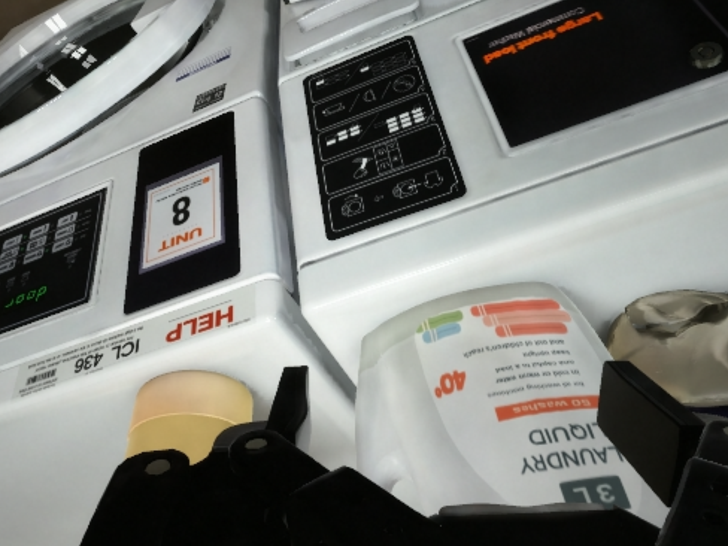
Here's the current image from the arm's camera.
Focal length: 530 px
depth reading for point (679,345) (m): 0.407
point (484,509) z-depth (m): 0.095
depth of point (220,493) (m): 0.104
